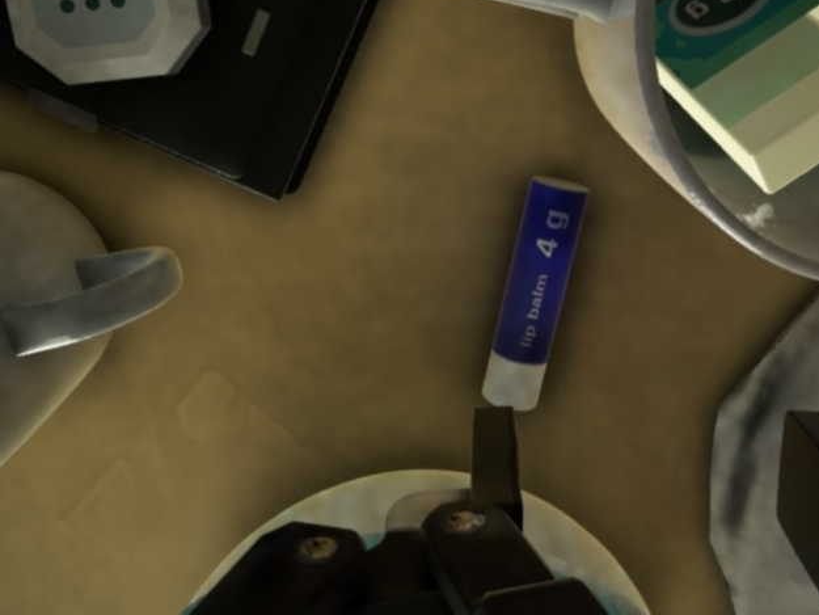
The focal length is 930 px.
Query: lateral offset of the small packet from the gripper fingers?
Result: Probably 3.8 cm right.
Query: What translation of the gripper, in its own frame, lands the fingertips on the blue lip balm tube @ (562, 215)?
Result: You'd move 0.6 cm left, 2.3 cm up and 9.8 cm forward.
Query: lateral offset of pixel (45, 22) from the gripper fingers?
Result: Probably 13.3 cm left.
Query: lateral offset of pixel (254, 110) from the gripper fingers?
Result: Probably 9.0 cm left.
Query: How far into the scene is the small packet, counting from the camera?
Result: Its depth is about 21.9 cm.
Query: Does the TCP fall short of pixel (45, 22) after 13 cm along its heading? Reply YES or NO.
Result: NO
